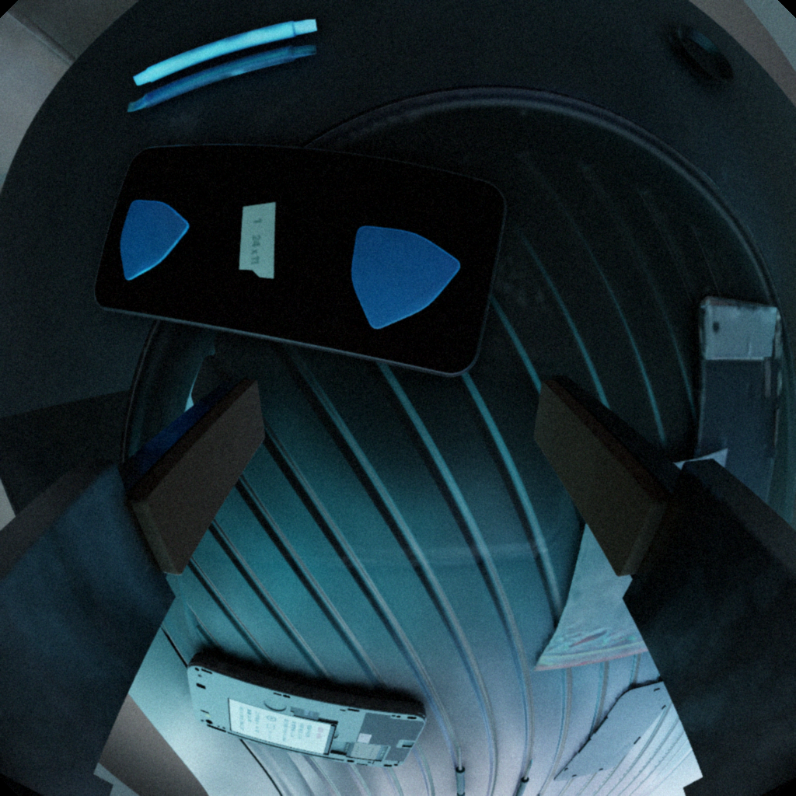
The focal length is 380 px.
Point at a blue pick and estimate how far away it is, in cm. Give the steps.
Pixel: (386, 285)
Edge pixels: (353, 285), (439, 247)
Span in pixels = √((439 - 353)² + (285 - 247)²) = 94 px
Physical span ≈ 2.8 cm
Distance from the camera = focal length × physical span / span in pixels = 380 × 2.8 / 94 = 11.3 cm
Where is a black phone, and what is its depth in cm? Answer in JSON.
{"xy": [387, 193], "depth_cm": 10.4}
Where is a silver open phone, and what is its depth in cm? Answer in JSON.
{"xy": [386, 724], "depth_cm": 12.7}
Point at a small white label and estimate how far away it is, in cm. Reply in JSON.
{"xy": [254, 234], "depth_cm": 10.4}
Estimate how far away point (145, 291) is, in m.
0.106
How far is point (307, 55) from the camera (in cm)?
10.1
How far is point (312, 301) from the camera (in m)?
0.108
